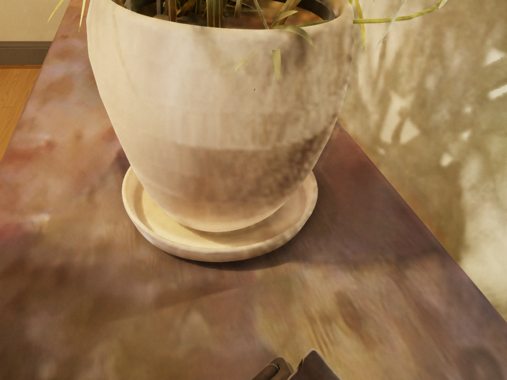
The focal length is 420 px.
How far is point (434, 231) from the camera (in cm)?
36.9
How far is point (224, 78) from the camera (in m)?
0.210
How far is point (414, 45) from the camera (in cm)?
37.3
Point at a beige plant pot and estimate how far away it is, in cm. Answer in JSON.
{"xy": [152, 102], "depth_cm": 22.3}
